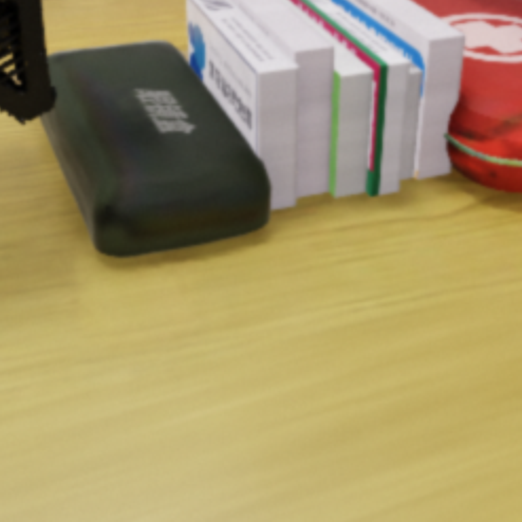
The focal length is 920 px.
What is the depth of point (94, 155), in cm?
43.6
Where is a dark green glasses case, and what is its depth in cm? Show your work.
Position in the image: (140, 144)
Edge pixels: (65, 179), (224, 112)
Size in the image = sqrt((224 - 65)^2 + (179 - 112)^2) = 173 px
True size: about 8.7 cm
Depth = focal length * true size / size in the image = 920 * 8.7 / 173 = 46.3 cm
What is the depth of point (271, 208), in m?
0.458
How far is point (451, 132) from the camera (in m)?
0.476
